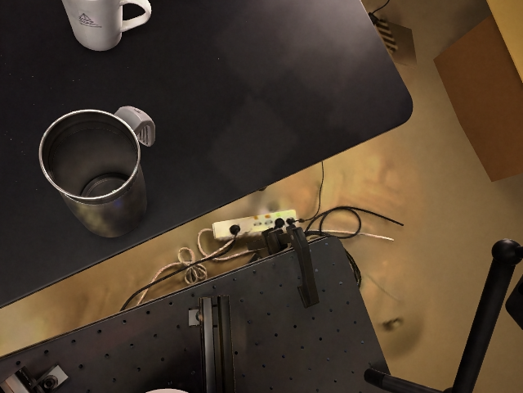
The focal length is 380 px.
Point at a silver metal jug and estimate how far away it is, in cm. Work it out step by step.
Pixel: (113, 208)
Edge pixels: (39, 161), (142, 175)
Span in pixels = √((142 − 39)² + (175 − 161)²) = 104 px
Real span ≈ 9.9 cm
Depth = focal length × real span ÷ span in pixels = 380 × 9.9 ÷ 104 = 36.2 cm
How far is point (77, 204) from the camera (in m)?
0.368
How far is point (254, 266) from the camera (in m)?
0.552
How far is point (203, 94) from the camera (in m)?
0.631
